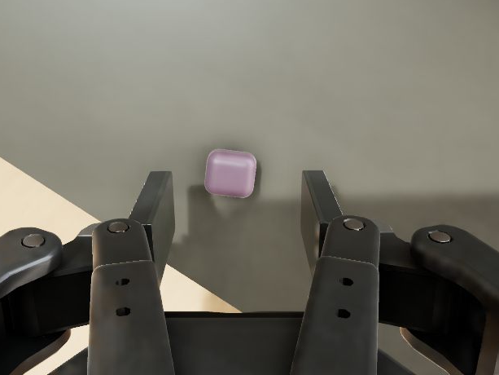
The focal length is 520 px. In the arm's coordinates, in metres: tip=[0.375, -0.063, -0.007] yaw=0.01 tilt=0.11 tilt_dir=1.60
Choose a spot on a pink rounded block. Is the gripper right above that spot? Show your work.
Pink rounded block: at (235, 166)
Going straight down, the gripper lands at: (238, 182)
Gap right in the image ≈ -0.001 m
Gap up in the image ≈ 0.006 m
Image right, in the arm's axes = (cos(yaw), sin(yaw)) = (cos(0.01), sin(0.01)) = (1.000, 0.010)
Image up, in the arm's axes = (-sin(yaw), cos(yaw)) = (-0.010, 1.000)
Move = gap right * image right + gap up * image up = -0.001 * (1.000, 0.010) + 0.006 * (-0.010, 1.000) = (-0.001, 0.006) m
New position = tip + move = (0.375, -0.063) + (-0.001, 0.006) = (0.374, -0.057) m
Length of the move = sqrt((-0.001)^2 + 0.006^2) = 0.006 m
Lined up (within 0.02 m)? 0.006 < 0.02, so yes
